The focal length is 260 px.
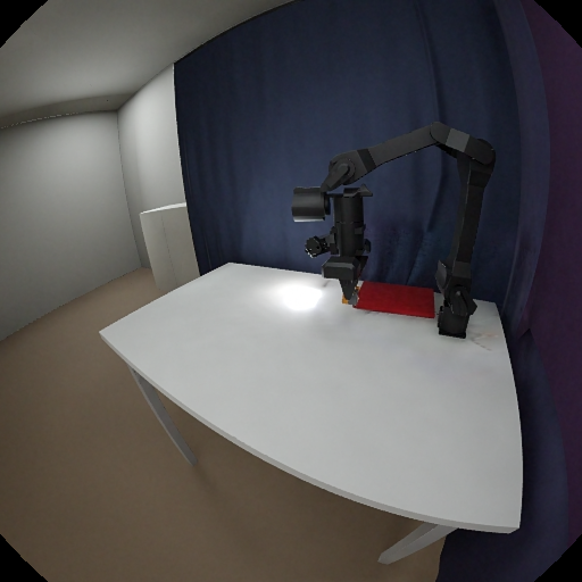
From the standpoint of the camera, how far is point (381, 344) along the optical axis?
496 mm

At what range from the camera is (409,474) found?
0.245 m

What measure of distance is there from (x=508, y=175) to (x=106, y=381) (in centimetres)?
229.3

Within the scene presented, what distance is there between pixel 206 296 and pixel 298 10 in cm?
103.1

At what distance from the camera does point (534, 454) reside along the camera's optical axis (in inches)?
8.40

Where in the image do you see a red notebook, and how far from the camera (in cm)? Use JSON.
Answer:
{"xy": [371, 292], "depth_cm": 68.2}

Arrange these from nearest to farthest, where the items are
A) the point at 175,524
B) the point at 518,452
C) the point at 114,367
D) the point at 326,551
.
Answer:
the point at 518,452, the point at 326,551, the point at 175,524, the point at 114,367

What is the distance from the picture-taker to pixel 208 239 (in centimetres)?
114.0

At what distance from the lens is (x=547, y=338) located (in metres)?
0.280

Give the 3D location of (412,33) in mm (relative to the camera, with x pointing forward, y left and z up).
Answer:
(410, -334, 710)

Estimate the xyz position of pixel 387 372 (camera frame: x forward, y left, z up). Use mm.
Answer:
(424, -169, -143)

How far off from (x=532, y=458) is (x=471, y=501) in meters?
0.156

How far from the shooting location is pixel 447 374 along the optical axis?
0.391 meters

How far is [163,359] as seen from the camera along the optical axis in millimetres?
503

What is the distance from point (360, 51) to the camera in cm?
51.0

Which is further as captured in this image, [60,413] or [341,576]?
[60,413]

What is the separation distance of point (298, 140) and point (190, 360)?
720 millimetres

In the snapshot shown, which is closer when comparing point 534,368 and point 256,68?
point 534,368
